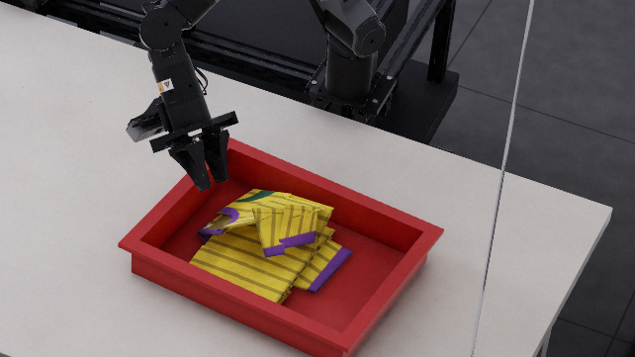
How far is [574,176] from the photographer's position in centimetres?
419.7

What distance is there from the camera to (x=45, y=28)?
10.549 feet

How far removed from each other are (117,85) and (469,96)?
1.43 m

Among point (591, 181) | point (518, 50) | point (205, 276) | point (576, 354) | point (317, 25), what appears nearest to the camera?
point (205, 276)

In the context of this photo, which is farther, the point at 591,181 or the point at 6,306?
the point at 591,181

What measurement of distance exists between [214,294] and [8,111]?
535mm

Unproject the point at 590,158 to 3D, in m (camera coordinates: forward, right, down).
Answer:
(4.246, 0.596, -0.043)

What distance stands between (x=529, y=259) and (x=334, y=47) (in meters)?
0.46

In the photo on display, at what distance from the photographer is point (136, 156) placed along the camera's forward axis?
2989 millimetres

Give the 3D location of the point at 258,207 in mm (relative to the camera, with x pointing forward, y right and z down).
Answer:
(2817, -85, 41)

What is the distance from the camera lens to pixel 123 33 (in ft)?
10.74

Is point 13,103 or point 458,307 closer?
point 458,307

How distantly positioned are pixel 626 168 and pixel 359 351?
165.6 cm

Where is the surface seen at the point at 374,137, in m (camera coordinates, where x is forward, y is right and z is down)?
(3.067, 0.089, -0.064)

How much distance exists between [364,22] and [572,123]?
4.792ft

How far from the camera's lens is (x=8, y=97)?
307.3 cm

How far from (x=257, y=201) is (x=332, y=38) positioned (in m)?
0.32

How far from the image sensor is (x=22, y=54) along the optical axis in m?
3.16

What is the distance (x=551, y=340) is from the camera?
3.82 metres

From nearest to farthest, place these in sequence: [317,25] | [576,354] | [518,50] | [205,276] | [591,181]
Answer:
[205,276], [317,25], [576,354], [591,181], [518,50]

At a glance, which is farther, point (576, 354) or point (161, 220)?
point (576, 354)

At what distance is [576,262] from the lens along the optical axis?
2885 millimetres

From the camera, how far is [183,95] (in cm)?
273.7
